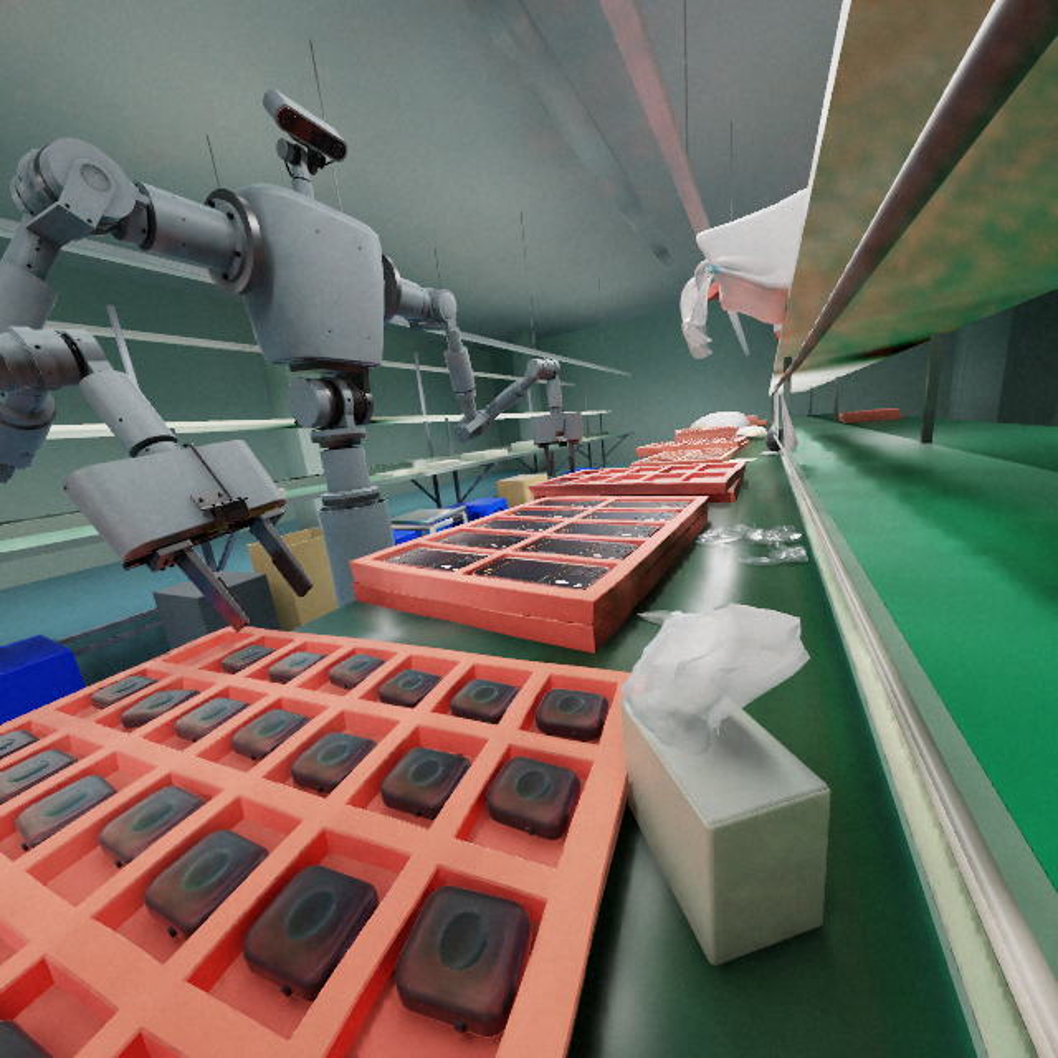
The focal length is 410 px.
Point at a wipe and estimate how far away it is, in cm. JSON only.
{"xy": [726, 652], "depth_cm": 14.9}
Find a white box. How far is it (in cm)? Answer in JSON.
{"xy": [744, 809], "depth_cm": 15.6}
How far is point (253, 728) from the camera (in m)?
0.310
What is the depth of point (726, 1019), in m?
0.154
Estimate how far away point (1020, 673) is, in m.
0.279
